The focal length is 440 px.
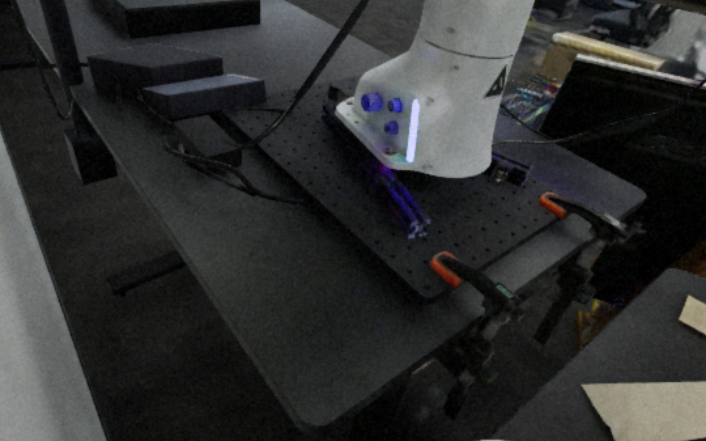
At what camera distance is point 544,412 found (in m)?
0.45

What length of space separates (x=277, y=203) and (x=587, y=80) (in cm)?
73.7

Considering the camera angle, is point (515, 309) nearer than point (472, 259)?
Yes

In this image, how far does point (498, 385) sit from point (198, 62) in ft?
4.31

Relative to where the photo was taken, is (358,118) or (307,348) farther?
(358,118)

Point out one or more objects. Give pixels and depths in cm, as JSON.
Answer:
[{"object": "dark rectangular block", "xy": [220, 93], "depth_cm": 64.8}, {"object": "cane sugar packet", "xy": [705, 314], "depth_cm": 58.1}, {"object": "flat black box", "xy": [191, 9], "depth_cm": 91.4}]

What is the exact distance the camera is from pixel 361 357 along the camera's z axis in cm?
40.0

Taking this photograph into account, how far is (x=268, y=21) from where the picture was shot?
106.1cm

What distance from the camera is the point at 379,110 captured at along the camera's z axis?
1.800 feet

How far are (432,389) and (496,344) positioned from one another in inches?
15.65

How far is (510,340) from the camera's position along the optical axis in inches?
62.81

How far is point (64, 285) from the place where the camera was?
1.53 metres

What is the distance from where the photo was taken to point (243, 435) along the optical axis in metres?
1.23

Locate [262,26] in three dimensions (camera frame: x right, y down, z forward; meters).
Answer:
(-0.216, -0.459, 1.028)

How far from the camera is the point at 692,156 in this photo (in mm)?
944

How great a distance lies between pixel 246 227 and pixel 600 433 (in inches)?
16.81

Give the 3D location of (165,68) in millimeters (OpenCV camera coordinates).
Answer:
(-287, -232, 664)

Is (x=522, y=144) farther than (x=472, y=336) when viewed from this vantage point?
Yes
